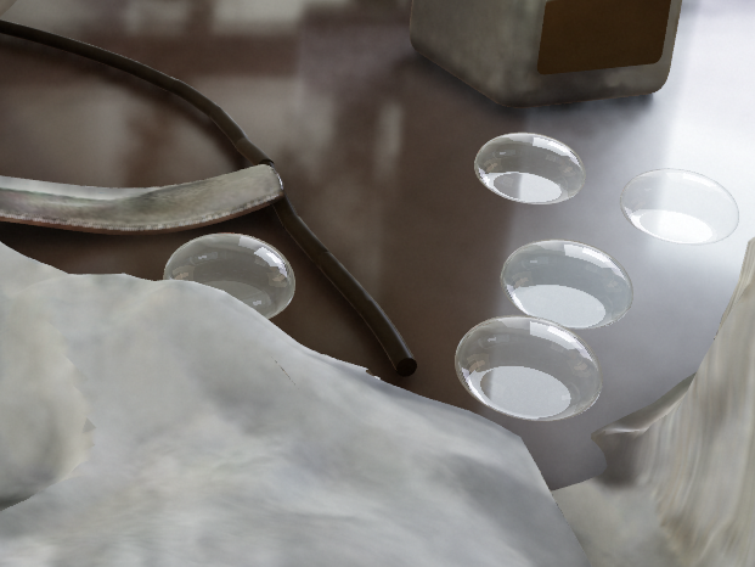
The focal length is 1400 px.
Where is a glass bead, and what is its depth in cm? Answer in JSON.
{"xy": [559, 167], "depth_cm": 23.9}
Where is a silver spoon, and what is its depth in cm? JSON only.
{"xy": [29, 203], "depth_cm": 22.0}
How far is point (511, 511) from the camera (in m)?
0.138
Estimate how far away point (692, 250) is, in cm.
23.0
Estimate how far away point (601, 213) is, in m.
0.241
